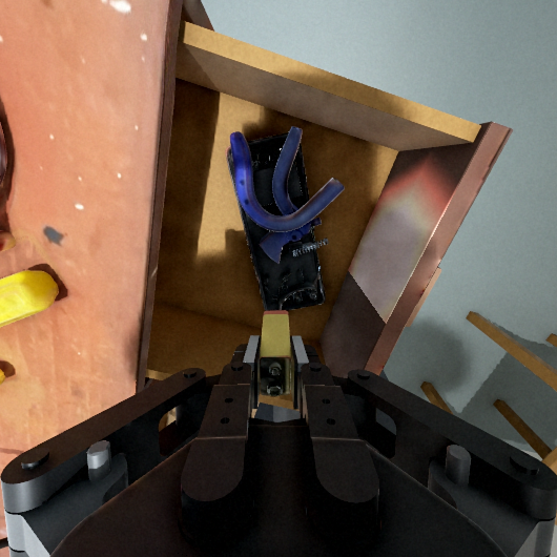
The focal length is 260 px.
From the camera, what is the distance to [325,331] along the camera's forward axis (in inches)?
13.86

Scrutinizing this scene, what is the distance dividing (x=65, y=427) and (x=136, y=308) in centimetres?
15.1

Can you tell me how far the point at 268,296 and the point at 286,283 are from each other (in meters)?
0.027

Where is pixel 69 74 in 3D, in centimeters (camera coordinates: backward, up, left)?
(-13.0, 10.7, 10.9)

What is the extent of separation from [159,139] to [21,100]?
2.91 inches

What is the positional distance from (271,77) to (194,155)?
0.136 meters

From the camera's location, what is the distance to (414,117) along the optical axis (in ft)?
0.532

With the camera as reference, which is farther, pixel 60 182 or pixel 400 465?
pixel 60 182

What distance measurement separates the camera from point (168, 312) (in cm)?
32.2

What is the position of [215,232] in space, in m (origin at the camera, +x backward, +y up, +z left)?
(-0.300, 0.054, 0.073)

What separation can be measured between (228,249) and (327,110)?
6.86 inches

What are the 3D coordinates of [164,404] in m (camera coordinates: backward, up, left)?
(-0.087, -0.041, 0.038)

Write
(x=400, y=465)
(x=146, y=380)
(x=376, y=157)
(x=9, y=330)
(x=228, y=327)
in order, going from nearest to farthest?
(x=400, y=465) < (x=9, y=330) < (x=146, y=380) < (x=376, y=157) < (x=228, y=327)

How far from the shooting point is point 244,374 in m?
0.105

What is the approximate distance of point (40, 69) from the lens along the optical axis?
0.129 m

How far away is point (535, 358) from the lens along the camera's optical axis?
0.784 metres

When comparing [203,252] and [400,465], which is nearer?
[400,465]

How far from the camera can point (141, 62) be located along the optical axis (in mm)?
129

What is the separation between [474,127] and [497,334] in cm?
99.6

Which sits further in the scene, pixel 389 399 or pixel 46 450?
pixel 389 399

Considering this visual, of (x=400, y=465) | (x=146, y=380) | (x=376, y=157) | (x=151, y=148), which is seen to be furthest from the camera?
(x=376, y=157)

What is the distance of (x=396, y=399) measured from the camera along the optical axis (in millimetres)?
91

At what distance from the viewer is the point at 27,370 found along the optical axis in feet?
0.684
